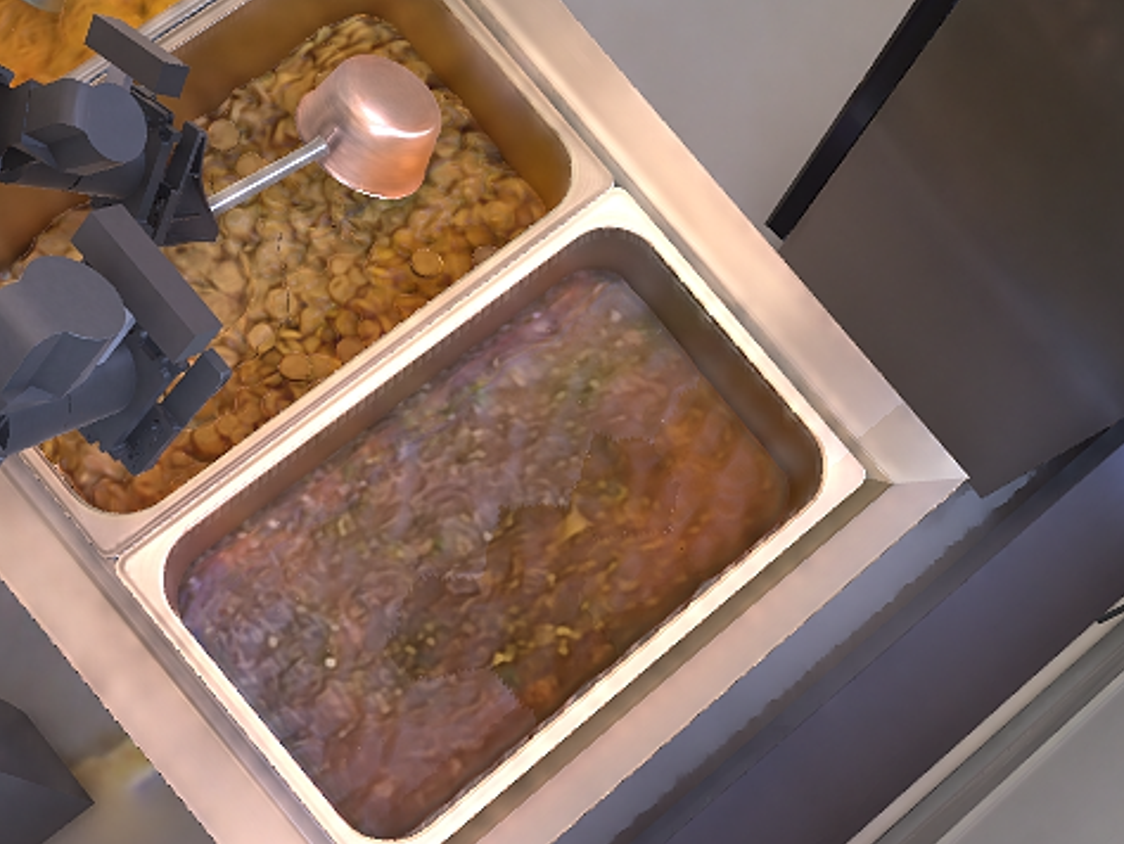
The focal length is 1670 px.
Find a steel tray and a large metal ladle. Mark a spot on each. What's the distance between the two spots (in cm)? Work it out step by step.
Steel tray: at (262, 477), depth ~ 133.1 cm
Large metal ladle: at (378, 114), depth ~ 141.5 cm
Difference across the image ~ 32.0 cm
Depth difference = 141.5 - 133.1 = 8.4 cm
Total distance = sqrt(difference across the image**2 + depth difference**2) = sqrt(32.0**2 + 8.4**2) = 33.1 cm
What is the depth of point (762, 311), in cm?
141.1
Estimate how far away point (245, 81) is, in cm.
152.5
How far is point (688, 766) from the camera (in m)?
2.116
